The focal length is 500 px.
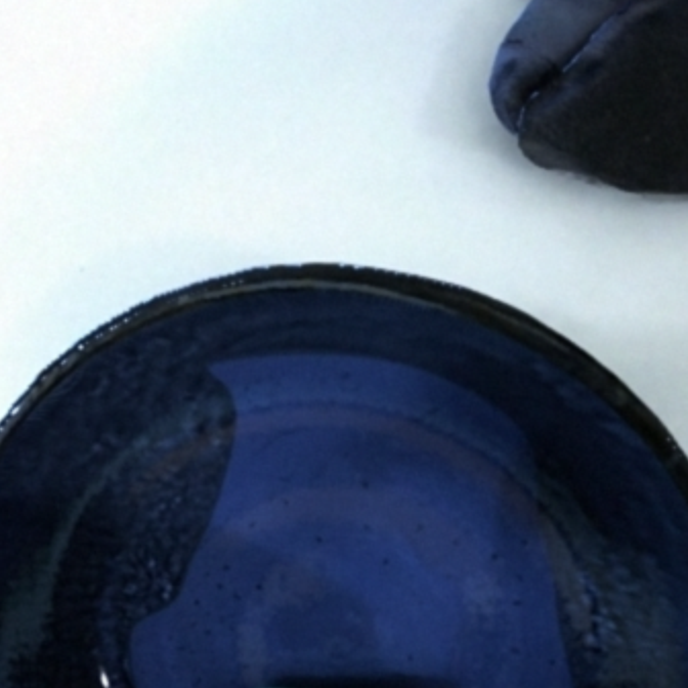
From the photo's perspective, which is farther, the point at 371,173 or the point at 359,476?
the point at 371,173

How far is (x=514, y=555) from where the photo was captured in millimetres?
117

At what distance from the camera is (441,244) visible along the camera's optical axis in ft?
0.503

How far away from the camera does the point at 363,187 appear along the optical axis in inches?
6.29

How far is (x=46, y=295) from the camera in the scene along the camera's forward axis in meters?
0.167

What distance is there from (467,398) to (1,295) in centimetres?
18.3

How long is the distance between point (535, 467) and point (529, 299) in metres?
0.059

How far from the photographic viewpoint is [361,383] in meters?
0.116

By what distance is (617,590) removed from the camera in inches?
3.84

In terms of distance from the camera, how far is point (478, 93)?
0.534 ft

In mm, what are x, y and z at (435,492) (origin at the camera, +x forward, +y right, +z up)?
(122, 23, -38)

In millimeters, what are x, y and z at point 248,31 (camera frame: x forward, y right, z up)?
(179, -43, 132)

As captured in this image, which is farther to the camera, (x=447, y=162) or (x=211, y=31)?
(x=211, y=31)

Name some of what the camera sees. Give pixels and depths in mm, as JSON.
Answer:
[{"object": "dark cloth", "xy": [662, 35], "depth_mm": 127}]

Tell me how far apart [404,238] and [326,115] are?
0.057 metres

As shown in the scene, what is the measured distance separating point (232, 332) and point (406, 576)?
0.270 ft

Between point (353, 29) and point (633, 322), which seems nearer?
point (633, 322)

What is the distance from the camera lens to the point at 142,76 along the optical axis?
0.181m
